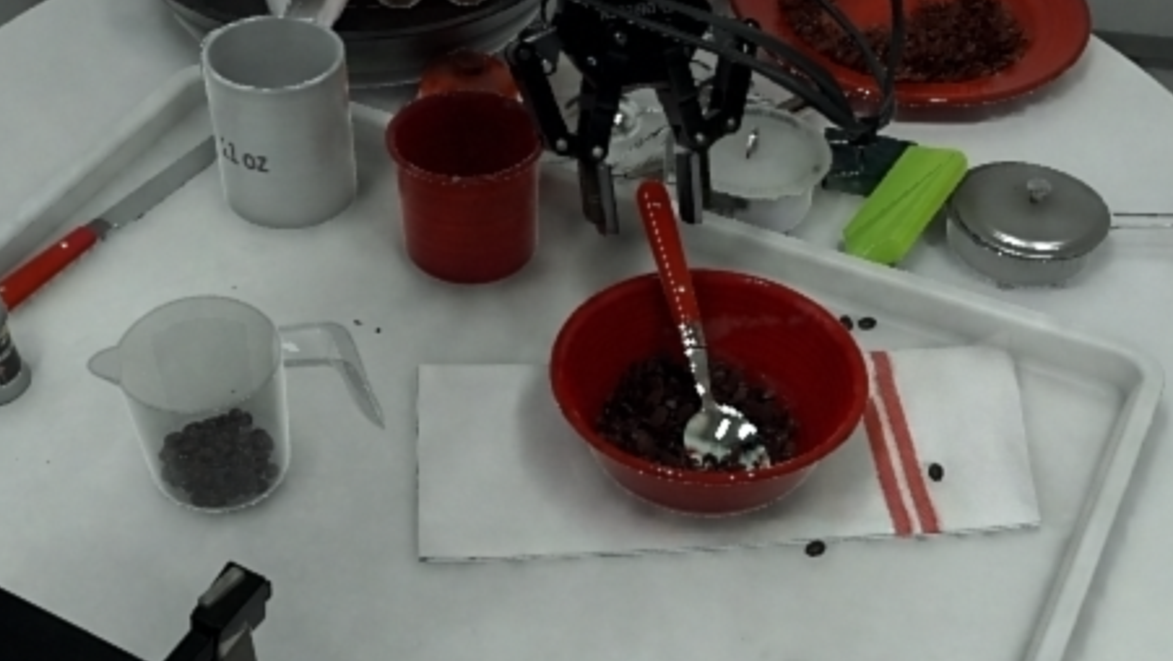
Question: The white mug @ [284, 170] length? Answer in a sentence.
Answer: The maximum extent of the white mug @ [284, 170] is roughly 4.9 in.

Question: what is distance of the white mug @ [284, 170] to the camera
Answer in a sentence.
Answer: Measured from the camera, the white mug @ [284, 170] is 38.5 in away.

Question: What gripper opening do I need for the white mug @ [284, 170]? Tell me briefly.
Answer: The width of the white mug @ [284, 170] is 3.1 in.

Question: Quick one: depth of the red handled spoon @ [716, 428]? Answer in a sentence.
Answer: Judging by eye, the red handled spoon @ [716, 428] is 34.9 in from the camera.

